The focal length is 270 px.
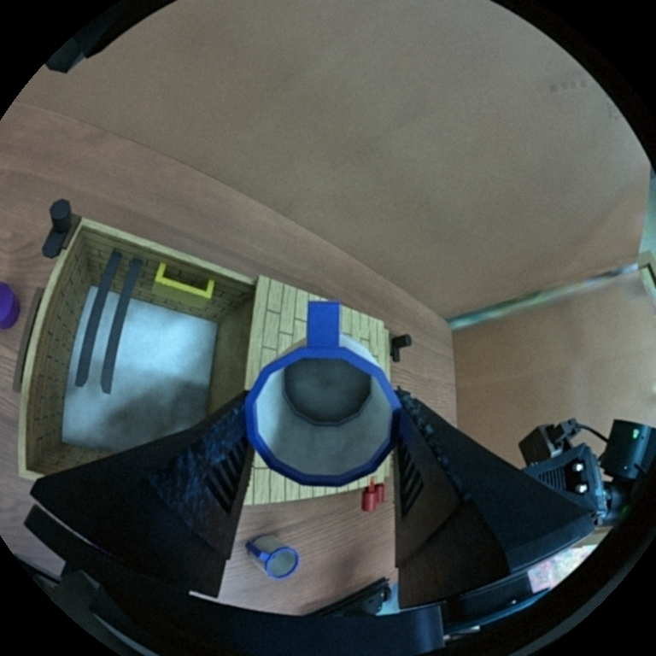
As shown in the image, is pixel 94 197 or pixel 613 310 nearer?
pixel 94 197

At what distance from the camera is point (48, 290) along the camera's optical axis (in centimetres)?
10.7

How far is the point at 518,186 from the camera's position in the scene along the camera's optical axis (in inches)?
13.51

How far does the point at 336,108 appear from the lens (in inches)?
10.67

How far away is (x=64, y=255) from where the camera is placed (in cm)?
11.8

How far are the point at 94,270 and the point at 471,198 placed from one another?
1.831 feet

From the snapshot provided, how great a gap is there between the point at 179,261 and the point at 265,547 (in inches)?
13.53

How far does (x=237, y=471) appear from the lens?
0.077 m

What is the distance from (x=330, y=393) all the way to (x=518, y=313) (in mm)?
855

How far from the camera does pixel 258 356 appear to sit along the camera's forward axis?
204 millimetres

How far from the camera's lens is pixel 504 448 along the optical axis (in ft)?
2.078

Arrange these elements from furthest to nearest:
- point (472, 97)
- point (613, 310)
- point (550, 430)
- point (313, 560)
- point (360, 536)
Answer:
point (613, 310), point (360, 536), point (313, 560), point (472, 97), point (550, 430)

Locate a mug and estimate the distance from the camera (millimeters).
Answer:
(301, 401), 133 millimeters

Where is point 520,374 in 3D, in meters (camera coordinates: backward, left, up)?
(-0.667, -0.593, -0.143)

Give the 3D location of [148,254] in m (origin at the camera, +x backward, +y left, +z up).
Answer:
(-0.176, 0.145, 0.059)

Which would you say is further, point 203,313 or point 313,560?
point 313,560

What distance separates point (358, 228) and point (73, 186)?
0.494 m

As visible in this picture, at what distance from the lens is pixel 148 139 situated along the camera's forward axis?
0.908 feet
